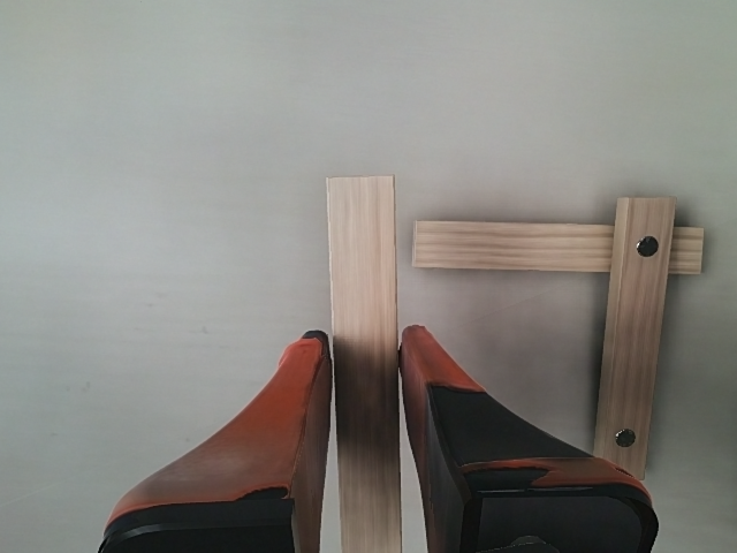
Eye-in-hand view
Seen from the camera, the spot at x=40, y=514 lies at a depth of 18 cm.
The spot at x=466, y=188 and the spot at x=93, y=190 sit about 14 cm from each other.
Straight-line distance, the plain light wooden stick at x=508, y=250 to the plain pale wooden stick at x=377, y=417: 8 cm.
